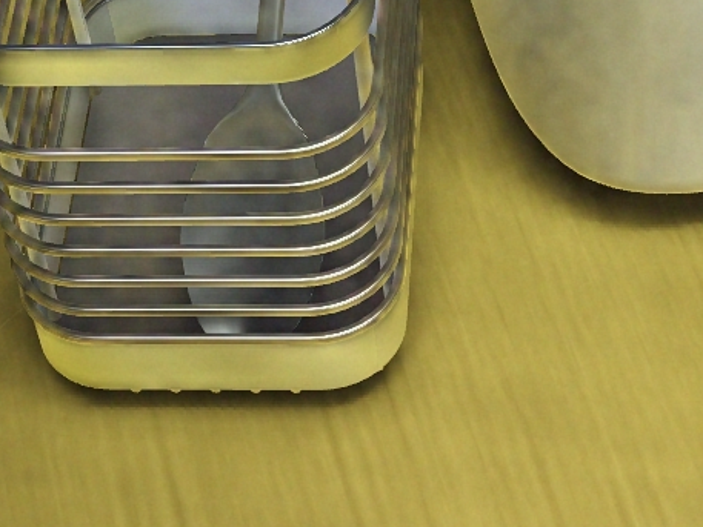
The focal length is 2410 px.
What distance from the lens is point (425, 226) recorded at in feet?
1.630

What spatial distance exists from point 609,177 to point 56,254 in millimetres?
114

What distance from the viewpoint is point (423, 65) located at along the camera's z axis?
52.6 centimetres

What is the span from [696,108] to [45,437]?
0.141m

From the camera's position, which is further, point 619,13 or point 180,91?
point 180,91

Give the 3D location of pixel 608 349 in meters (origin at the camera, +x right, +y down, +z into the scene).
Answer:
(0.050, 0.017, 0.473)

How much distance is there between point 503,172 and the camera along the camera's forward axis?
50.4cm

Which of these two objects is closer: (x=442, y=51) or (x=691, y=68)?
(x=691, y=68)

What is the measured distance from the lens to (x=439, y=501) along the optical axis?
454mm

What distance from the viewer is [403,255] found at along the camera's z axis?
0.459 meters

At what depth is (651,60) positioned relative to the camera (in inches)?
17.63

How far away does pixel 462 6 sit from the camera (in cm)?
53.6

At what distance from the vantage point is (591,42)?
44.9 cm

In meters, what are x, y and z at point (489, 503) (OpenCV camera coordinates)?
(0.026, 0.045, 0.453)

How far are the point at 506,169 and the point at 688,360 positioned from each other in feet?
0.203

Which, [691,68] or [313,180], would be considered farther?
[691,68]

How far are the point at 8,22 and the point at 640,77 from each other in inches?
6.42
